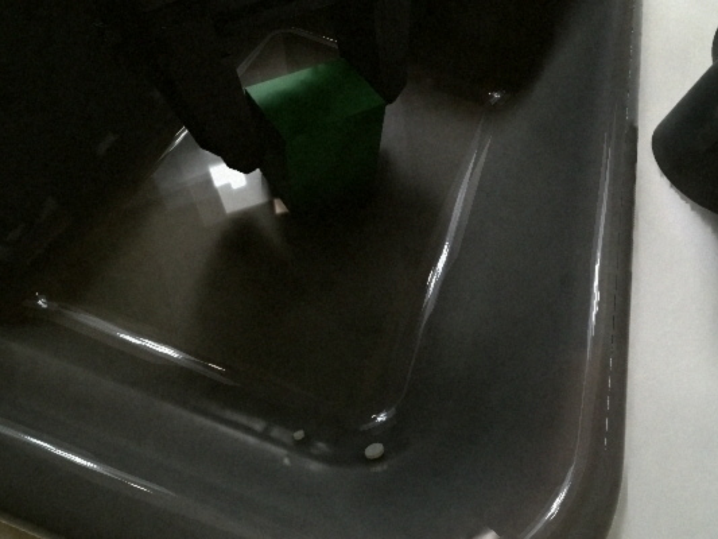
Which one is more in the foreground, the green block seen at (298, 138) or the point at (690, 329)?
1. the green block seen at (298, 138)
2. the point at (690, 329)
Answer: 2. the point at (690, 329)
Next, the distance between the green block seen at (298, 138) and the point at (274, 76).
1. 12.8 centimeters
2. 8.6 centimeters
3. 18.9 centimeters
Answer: 2. 8.6 centimeters
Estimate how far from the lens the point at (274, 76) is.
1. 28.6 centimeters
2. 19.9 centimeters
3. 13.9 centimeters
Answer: 2. 19.9 centimeters
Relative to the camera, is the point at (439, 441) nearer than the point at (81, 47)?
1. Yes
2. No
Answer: 1. Yes
